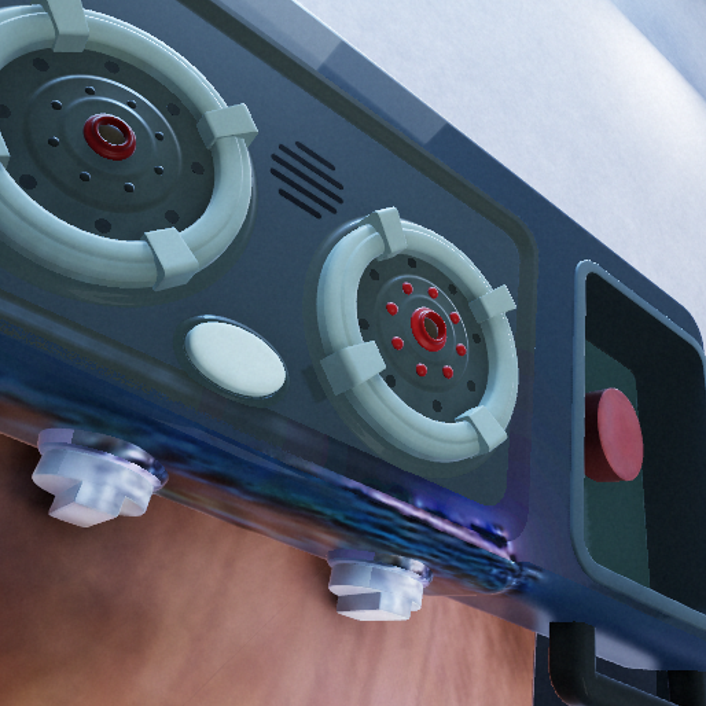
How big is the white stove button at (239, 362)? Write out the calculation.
Actual span: about 2.8 cm
Edge pixels: (191, 330), (278, 388)
Span in pixels = sqrt((278 - 191)^2 + (388 - 330)^2) = 105 px
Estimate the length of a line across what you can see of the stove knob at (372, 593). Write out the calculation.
Actual span: about 2.9 cm
Edge pixels: (328, 588), (421, 599)
Span in pixels = sqrt((421 - 328)^2 + (599 - 588)^2) = 94 px
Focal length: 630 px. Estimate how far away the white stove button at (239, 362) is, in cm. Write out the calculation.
Depth = focal length * actual span / span in pixels = 630 * 2.8 / 105 = 16.8 cm
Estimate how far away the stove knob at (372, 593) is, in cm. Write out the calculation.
Depth = focal length * actual span / span in pixels = 630 * 2.9 / 94 = 19.4 cm
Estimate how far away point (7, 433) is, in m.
0.165
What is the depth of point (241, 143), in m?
0.186
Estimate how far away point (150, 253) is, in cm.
15.6
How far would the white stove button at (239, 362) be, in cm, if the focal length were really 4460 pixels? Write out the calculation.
Depth = focal length * actual span / span in pixels = 4460 * 2.8 / 105 = 118.9 cm
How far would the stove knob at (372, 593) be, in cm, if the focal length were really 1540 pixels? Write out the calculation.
Depth = focal length * actual span / span in pixels = 1540 * 2.9 / 94 = 47.5 cm
